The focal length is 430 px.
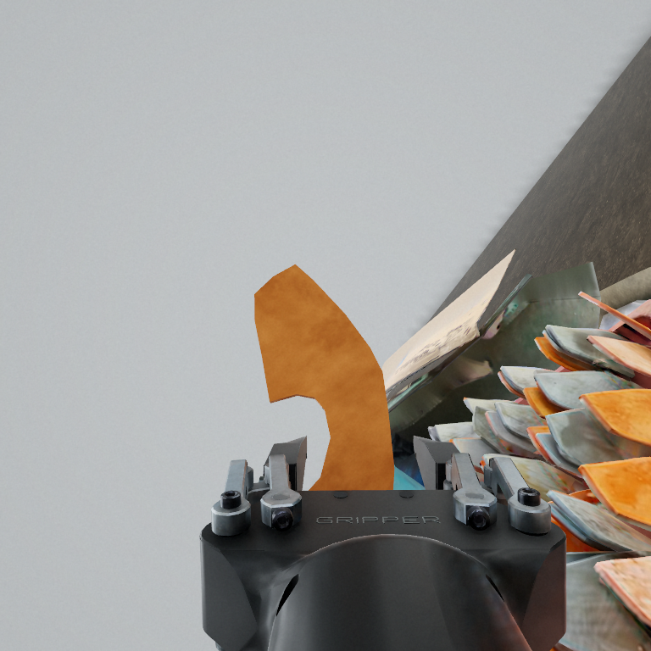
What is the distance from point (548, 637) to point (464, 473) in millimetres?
43

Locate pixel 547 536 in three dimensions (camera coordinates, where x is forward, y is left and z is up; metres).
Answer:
(0.106, -0.055, -0.052)

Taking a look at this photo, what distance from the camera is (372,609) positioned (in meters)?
0.06

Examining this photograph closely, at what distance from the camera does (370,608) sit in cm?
6.5

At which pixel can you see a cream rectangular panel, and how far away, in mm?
[447,329], 782 mm

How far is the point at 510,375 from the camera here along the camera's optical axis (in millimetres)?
497

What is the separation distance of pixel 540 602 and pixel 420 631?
2.20 inches

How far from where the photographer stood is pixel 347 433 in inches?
9.46

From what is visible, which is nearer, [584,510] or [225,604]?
[225,604]

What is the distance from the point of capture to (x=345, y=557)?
0.08 metres

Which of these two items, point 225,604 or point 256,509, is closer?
point 225,604

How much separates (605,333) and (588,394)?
19.1 centimetres

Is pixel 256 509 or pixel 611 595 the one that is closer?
pixel 256 509

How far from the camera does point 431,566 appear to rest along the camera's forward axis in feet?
0.25

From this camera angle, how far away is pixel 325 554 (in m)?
0.09

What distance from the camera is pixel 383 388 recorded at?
0.819 feet

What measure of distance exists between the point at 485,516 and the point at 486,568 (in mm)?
18

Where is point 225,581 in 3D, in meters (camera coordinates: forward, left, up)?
(0.101, 0.023, -0.060)
